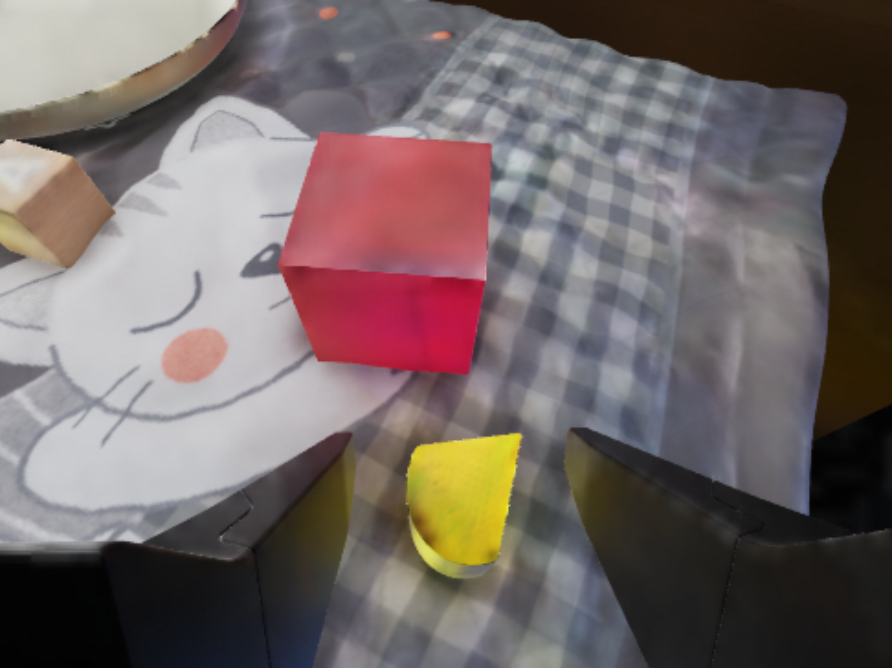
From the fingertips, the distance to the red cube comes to 63 mm.
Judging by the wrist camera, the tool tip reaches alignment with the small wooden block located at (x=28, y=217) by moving up.
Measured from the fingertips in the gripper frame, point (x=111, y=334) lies 111 mm to the left, 13 mm up and 58 mm forward.
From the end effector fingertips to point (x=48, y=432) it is 129 mm.
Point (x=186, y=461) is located 85 mm from the end effector's fingertips.
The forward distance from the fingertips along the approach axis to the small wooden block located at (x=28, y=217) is 67 mm.
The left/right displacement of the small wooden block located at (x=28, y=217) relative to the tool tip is 137 mm to the left.
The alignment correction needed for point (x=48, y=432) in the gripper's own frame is 122 mm to the left and 12 mm down.
